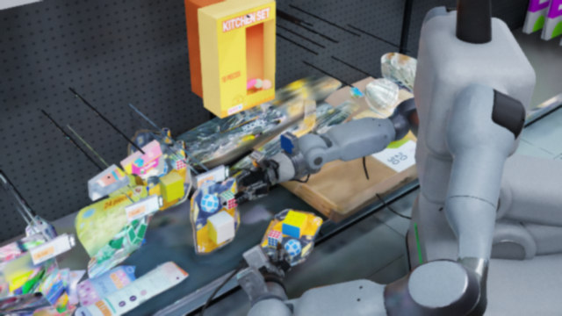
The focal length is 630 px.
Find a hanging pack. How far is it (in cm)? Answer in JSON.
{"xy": [137, 166], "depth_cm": 140.4}
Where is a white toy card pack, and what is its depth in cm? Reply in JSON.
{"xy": [162, 279], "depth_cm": 158.0}
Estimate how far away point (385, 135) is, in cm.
172.5
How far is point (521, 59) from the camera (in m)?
1.24
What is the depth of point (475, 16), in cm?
126.3
